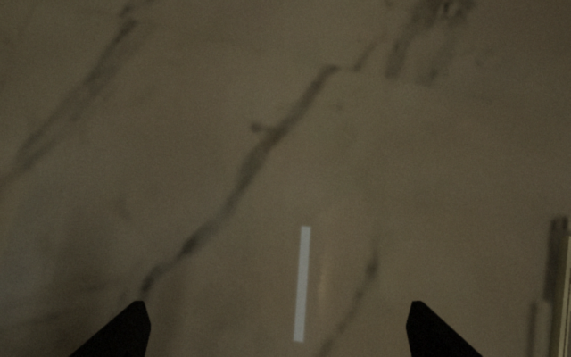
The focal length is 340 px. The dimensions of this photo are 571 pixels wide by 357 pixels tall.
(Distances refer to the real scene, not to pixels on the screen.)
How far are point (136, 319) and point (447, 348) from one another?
0.09 metres

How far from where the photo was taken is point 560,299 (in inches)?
22.16

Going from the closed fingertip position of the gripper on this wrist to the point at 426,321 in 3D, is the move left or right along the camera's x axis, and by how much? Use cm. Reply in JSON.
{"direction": "right", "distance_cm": 4.4}

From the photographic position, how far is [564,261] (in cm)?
58.4

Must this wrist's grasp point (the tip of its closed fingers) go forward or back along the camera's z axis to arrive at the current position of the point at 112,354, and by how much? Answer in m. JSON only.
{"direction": "back", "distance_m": 0.023}

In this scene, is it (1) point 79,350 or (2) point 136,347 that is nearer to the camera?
(1) point 79,350

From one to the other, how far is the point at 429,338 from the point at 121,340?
8.9 centimetres

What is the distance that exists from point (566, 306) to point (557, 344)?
6.4cm

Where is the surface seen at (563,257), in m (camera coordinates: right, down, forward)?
(0.476, 0.135, 0.589)

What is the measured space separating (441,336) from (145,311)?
3.62 inches

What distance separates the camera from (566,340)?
0.54 metres

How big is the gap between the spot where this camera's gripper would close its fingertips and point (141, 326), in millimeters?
45

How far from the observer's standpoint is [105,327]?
97 mm

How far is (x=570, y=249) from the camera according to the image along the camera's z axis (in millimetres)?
588

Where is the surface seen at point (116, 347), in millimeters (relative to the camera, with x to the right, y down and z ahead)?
(-47, 47, 96)

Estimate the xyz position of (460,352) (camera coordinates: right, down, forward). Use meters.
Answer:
(0.044, 0.044, 0.087)

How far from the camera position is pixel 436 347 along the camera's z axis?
9.6 centimetres

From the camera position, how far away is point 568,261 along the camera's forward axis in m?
0.58

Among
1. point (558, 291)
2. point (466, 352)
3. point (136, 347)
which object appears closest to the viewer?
point (466, 352)

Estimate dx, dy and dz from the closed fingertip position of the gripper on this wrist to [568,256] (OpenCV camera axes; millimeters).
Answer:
(484, 87, 466)

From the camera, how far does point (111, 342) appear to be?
0.305 ft

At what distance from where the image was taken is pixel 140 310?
0.365 ft

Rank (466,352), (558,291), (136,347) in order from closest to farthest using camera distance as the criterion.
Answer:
(466,352) < (136,347) < (558,291)

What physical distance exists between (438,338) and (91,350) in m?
0.09

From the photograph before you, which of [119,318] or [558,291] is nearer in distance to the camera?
[119,318]

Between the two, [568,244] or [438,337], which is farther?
[568,244]

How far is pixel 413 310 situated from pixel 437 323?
0.01 metres
